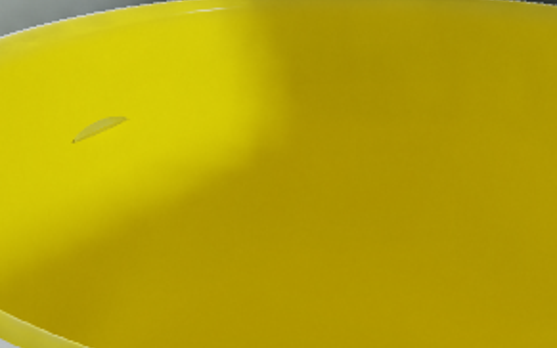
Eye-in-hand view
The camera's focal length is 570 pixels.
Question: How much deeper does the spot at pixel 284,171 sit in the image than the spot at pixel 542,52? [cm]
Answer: 2.0

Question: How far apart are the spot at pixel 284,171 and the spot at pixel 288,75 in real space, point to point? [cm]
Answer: 1.7

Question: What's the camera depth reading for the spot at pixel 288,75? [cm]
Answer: 8.9

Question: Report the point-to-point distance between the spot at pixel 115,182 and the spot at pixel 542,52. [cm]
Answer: 6.1

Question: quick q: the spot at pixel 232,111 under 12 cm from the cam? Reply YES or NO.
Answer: YES.

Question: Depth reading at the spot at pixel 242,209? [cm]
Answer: 9.7

